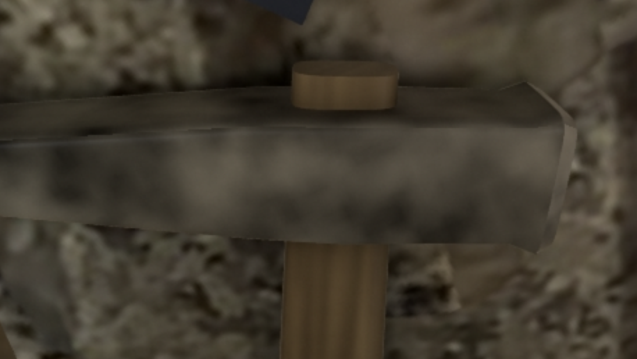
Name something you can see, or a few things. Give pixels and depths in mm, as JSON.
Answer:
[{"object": "hammer", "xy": [283, 152], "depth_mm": 122}]

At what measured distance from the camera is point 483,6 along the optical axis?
0.143 metres

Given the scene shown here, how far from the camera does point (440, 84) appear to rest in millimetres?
148

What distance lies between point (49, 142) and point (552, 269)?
11.9 cm

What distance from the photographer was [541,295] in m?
0.170

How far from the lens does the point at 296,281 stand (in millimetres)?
142

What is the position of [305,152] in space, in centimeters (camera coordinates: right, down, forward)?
(-0.2, -0.5, 12.2)

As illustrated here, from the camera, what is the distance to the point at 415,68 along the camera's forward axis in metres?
0.147

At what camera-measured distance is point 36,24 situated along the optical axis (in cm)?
14.1

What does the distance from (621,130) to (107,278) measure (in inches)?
4.90

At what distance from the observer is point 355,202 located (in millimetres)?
126

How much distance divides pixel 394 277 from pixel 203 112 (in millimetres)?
67

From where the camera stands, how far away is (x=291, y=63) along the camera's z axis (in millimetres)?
146

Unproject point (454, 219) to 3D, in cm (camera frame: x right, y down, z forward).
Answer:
(2.6, 0.8, 12.9)

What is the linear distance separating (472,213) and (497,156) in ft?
0.039
